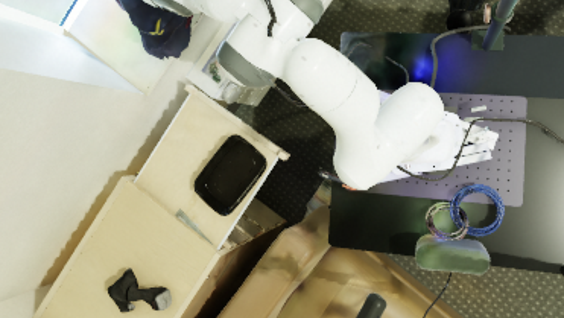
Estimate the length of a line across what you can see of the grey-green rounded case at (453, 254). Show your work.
Actual span ≈ 17.0 cm
Edge pixels: (416, 251), (489, 258)
Span in pixels = √((489 - 416)² + (258 - 251)²) = 73 px
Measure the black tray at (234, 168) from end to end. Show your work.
Actual span ≈ 21.7 cm
Edge pixels: (206, 204), (253, 146)
Span in pixels = √((253 - 206)² + (204 - 146)²) = 75 px
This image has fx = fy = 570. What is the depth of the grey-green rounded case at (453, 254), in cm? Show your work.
Depth = focal length × actual span / span in pixels = 570 × 17.0 / 73 = 132.7 cm
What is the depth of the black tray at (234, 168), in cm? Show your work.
Depth = focal length × actual span / span in pixels = 570 × 21.7 / 75 = 164.9 cm
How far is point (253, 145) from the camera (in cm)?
168.8
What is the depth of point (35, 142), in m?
1.41
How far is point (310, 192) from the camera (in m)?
2.34
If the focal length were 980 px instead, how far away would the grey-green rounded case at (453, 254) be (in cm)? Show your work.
Depth = focal length × actual span / span in pixels = 980 × 17.0 / 73 = 228.2 cm
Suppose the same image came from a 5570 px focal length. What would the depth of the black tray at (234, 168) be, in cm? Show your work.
Depth = focal length × actual span / span in pixels = 5570 × 21.7 / 75 = 1611.6 cm
